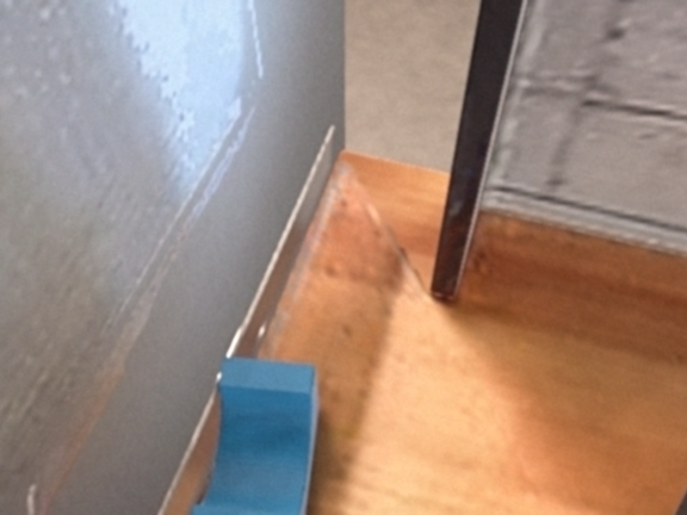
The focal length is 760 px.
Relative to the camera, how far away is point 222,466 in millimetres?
242

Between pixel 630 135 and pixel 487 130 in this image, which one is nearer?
pixel 487 130

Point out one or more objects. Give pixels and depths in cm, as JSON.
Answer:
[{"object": "blue toy", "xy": [272, 434], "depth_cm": 24.5}]

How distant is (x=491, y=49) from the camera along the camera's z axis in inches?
7.56

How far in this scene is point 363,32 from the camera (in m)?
1.483

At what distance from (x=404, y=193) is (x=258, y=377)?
11.5 cm

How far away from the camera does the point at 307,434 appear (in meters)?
0.245

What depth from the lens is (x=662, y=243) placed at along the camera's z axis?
0.300 metres

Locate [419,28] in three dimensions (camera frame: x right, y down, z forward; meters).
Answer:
(0.147, -0.448, 1.489)

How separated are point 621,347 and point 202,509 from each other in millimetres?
160

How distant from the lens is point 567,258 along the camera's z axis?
0.302 meters

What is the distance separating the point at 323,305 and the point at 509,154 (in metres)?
0.090

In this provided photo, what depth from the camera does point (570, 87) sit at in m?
0.252

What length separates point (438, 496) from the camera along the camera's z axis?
25.0cm

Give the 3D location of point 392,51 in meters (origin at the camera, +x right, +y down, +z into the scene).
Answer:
(0.094, -0.392, 1.452)

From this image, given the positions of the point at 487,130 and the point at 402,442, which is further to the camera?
the point at 402,442

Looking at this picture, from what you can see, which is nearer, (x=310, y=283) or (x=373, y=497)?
(x=373, y=497)
